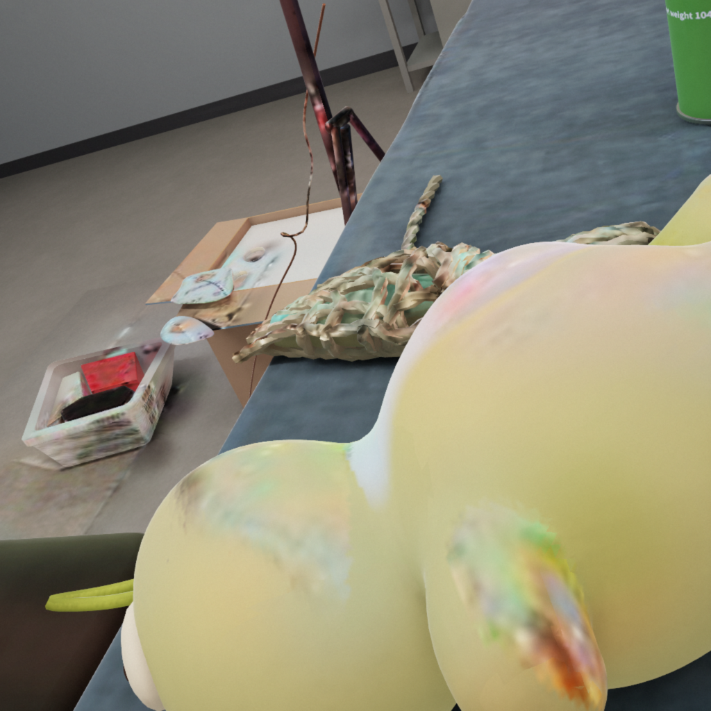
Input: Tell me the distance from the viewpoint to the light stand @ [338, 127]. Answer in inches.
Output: Roughly 35.1 inches
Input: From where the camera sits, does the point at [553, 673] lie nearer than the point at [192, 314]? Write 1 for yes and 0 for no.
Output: 1
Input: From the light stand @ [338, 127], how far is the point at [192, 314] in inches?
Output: Roughly 36.0 inches
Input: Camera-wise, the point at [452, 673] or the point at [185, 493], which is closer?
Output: The point at [452, 673]
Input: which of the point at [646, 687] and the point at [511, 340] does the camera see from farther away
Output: The point at [646, 687]
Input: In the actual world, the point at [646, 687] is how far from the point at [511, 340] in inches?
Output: Roughly 4.1 inches
